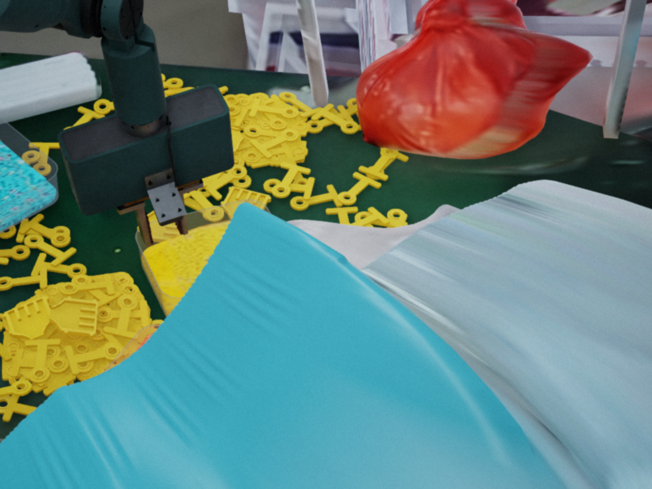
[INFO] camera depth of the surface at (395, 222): 1.8m
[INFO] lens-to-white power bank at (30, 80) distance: 1.9m
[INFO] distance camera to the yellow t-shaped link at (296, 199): 1.8m
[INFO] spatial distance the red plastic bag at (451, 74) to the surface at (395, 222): 0.2m
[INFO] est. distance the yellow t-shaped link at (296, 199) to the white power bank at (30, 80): 0.3m
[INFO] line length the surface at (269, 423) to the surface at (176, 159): 0.6m
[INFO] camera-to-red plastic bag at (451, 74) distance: 1.8m
